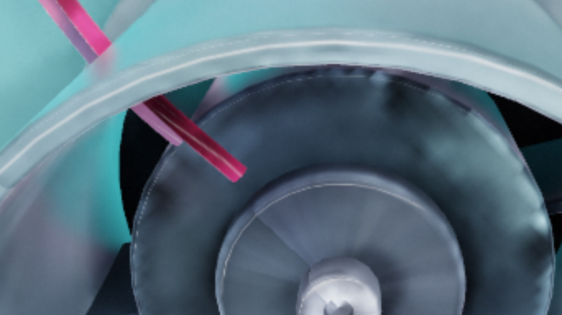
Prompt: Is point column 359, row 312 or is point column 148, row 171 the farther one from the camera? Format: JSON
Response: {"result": "point column 148, row 171"}

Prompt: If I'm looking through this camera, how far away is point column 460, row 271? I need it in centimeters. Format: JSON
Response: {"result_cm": 7.6}

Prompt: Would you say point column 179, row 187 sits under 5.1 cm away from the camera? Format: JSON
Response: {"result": false}

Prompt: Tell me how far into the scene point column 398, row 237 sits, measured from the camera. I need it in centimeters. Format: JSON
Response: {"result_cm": 7.5}

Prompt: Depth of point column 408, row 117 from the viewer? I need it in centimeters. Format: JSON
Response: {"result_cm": 7.5}

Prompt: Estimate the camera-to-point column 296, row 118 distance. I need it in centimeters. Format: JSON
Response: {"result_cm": 7.5}

